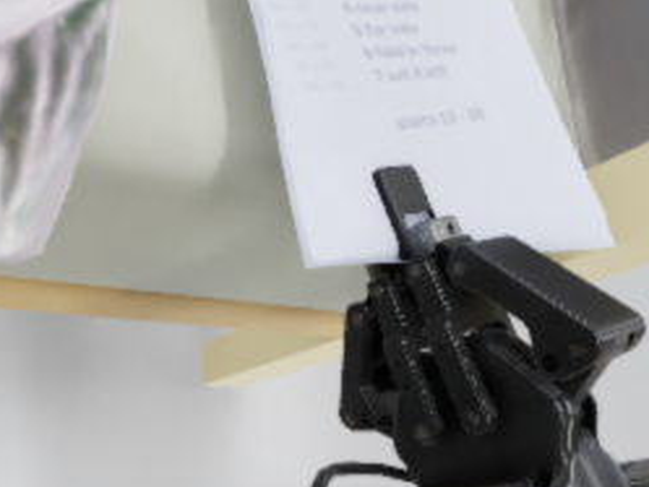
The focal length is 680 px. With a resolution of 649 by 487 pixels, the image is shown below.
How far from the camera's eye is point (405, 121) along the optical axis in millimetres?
308

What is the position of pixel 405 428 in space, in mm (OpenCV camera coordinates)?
(32, 77, 283)

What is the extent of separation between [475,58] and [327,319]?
0.245 meters

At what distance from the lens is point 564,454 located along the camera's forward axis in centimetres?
23.5

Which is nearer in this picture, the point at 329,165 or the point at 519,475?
the point at 519,475

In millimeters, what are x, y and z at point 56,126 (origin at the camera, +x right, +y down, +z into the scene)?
(-78, -34, 192)

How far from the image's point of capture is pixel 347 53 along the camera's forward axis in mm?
305

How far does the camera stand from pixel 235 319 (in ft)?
1.693

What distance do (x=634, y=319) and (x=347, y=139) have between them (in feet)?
0.392

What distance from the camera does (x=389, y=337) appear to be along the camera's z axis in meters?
0.279

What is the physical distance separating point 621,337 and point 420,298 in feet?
0.221

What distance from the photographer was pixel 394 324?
0.910ft

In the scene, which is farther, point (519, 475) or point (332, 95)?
point (332, 95)

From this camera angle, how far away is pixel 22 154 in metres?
0.190

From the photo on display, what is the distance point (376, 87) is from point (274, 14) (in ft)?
0.172

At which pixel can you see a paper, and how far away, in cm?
(402, 58), 32.5 cm

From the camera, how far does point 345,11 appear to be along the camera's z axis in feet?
1.035
